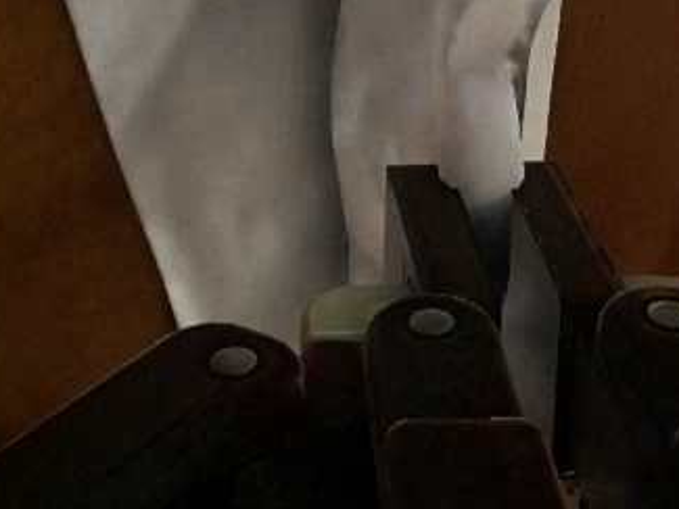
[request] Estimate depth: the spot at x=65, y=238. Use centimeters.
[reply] The camera is 21.5 cm from the spot at x=65, y=238.
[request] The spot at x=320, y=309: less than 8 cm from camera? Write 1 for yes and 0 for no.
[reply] 0
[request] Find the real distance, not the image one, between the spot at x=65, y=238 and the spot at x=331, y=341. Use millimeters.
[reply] ~91 mm
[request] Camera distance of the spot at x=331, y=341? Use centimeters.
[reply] Depth: 13.5 cm.
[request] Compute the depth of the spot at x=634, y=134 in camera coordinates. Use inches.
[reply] About 12.2 in.
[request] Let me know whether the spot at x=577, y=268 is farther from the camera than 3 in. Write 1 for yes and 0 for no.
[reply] 1
